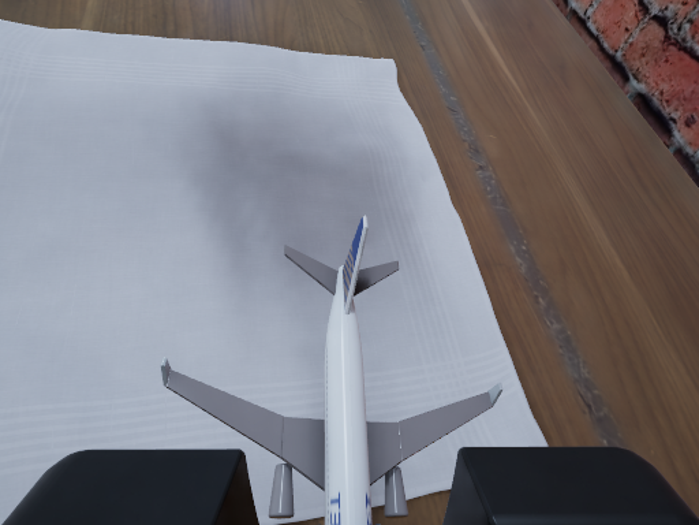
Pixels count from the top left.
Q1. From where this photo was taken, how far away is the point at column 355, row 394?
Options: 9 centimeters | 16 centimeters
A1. 16 centimeters

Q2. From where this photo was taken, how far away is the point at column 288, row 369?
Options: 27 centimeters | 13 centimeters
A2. 27 centimeters

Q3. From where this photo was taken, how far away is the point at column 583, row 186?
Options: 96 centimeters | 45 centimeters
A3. 45 centimeters

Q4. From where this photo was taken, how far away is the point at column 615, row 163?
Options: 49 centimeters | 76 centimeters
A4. 49 centimeters

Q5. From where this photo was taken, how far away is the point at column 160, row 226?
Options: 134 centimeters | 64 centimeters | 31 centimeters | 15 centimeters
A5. 31 centimeters

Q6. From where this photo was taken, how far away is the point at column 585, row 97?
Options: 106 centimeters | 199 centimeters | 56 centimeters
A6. 56 centimeters

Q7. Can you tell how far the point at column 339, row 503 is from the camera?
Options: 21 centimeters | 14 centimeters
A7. 14 centimeters

